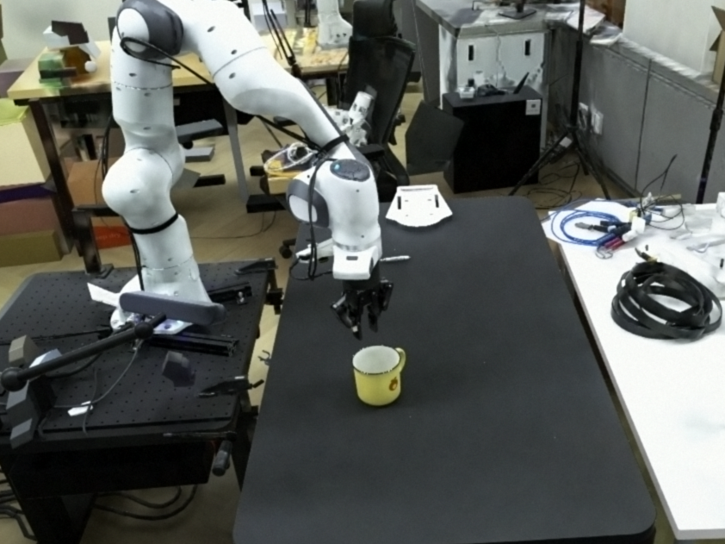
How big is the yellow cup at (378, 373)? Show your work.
True span ≈ 12.1 cm
Edge pixels: (378, 345), (378, 405)
Span in pixels = 405 - 345 = 60 px
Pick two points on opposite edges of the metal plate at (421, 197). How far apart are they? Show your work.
True span ≈ 17.4 cm
Edge pixels: (389, 210), (448, 207)
Span in pixels = sqrt((448 - 389)^2 + (210 - 207)^2) = 59 px
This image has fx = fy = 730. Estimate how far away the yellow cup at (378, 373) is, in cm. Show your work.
Distance = focal length * true span / span in pixels = 730 * 12.1 / 60 = 147.2 cm
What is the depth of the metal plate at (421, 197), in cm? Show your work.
Distance = focal length * true span / span in pixels = 730 * 17.4 / 59 = 215.3 cm
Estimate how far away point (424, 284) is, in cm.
182.1
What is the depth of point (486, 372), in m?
1.516
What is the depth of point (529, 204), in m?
2.187
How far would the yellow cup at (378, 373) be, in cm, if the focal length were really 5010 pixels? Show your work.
Distance = focal length * true span / span in pixels = 5010 * 12.1 / 60 = 1010.4 cm
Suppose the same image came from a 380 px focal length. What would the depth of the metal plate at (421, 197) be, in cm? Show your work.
Distance = focal length * true span / span in pixels = 380 * 17.4 / 59 = 112.1 cm
